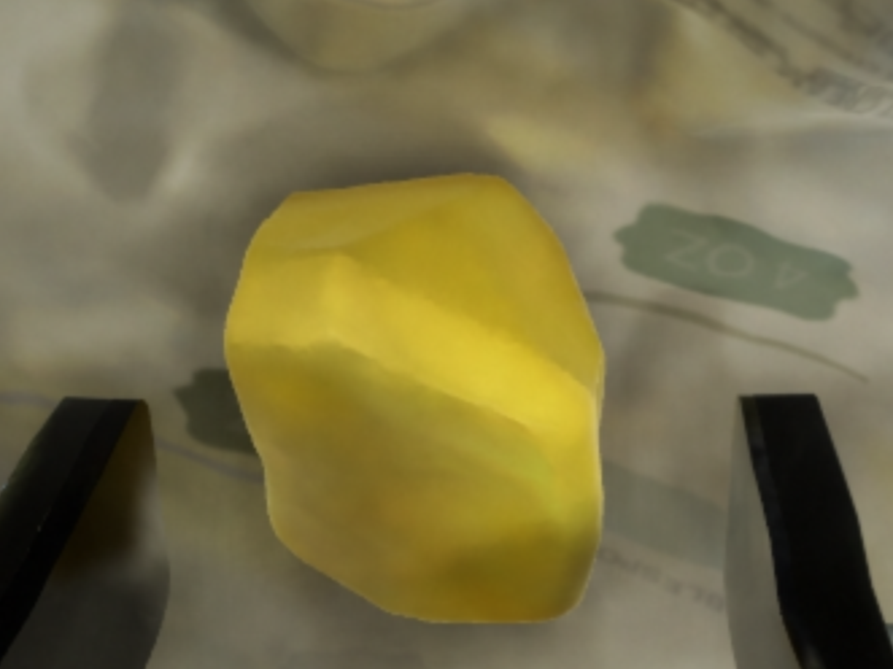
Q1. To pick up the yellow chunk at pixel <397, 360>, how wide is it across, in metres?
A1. 0.031 metres

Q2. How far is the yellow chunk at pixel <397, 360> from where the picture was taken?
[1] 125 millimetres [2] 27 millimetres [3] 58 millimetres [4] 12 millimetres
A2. [1]

